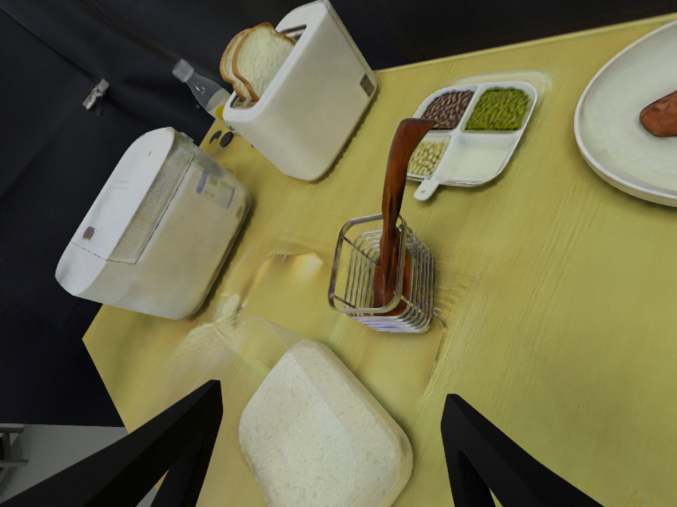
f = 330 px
Prompt: the silver wire utensil holder @ (420, 315) vs the white divided dish @ (493, 151), which is further away
Response: the white divided dish

Prompt: is the white rice cooker @ (152, 247) closer than 8 inches to the camera
Yes or no?
Response: no

Prompt: how much behind the brown wooden spoon @ (410, 134) is the spot at pixel (277, 471)
No need to be exact.
Response: ~5 inches

Prompt: How far does the spot at pixel (295, 81) lie from the point of view of this shot? No need to be exact.
Response: ~18 inches

Prompt: Of the spot at pixel (398, 123) and the spot at pixel (561, 301), which lies nearer to the camera?
Response: the spot at pixel (561, 301)

Prompt: From the camera, how far is the white toaster @ (304, 148)? No need to be exact.
Response: ~20 inches

Prompt: Estimate depth: the spot at pixel (169, 419). No need to be exact.
Response: ~3 inches

